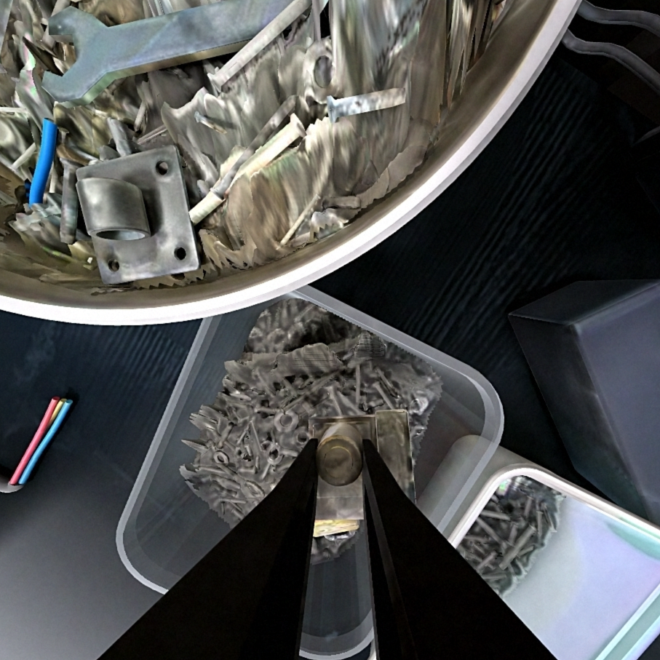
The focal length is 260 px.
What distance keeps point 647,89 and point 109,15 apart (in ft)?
3.179

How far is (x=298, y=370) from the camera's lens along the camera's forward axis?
164 mm

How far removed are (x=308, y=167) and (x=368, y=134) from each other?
0.020 m

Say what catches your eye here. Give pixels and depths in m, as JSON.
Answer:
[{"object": "flat grey spanner", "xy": [112, 46], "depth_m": 0.073}, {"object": "grey screws", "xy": [289, 347], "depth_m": 0.170}, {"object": "square grey bracket", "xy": [147, 231], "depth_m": 0.077}, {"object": "dark blue-grey box", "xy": [637, 425], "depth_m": 0.123}]

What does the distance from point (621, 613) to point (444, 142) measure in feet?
0.811

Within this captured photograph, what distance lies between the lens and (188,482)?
186mm

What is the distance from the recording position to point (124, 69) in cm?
7.4

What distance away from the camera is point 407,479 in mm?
105

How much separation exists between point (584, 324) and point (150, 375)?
0.866 feet

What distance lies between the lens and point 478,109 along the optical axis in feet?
0.221

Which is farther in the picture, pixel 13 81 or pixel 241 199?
pixel 13 81

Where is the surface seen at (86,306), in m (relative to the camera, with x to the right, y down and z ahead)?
(-0.072, -0.007, 0.080)

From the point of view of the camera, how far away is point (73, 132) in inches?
3.84

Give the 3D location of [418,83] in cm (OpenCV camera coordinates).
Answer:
(2.3, -6.4, 6.4)

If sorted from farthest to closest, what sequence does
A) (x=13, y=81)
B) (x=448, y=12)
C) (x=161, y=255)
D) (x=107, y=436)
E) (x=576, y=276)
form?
(x=107, y=436) > (x=576, y=276) > (x=13, y=81) > (x=161, y=255) > (x=448, y=12)

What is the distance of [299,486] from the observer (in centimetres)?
7.0

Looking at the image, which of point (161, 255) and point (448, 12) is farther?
point (161, 255)

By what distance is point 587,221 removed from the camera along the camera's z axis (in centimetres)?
15.4
